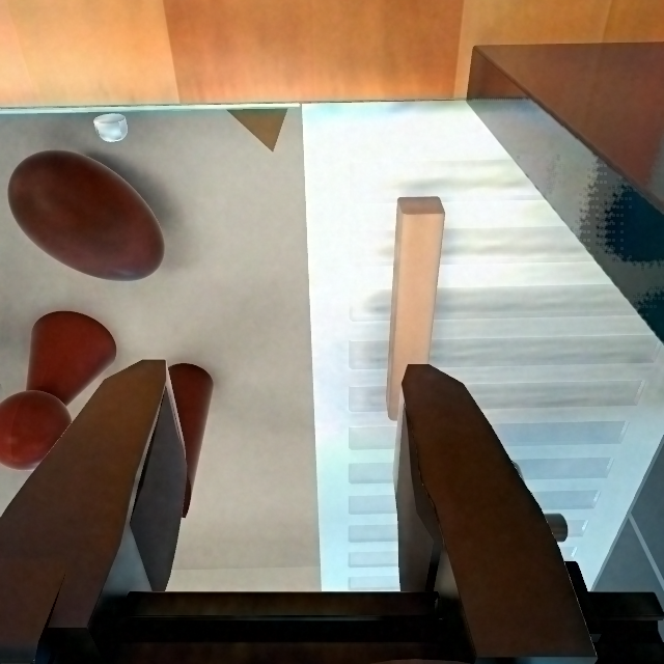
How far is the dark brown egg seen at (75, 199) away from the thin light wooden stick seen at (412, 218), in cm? ~12.7 centimetres.
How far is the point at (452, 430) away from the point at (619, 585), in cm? ~19.0 centimetres.
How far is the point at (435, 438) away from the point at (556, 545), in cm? ~2.2 centimetres.
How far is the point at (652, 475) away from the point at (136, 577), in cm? ~18.6 centimetres.
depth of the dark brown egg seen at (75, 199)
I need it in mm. ~204 millimetres.
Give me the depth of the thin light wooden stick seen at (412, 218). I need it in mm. ~137 millimetres.
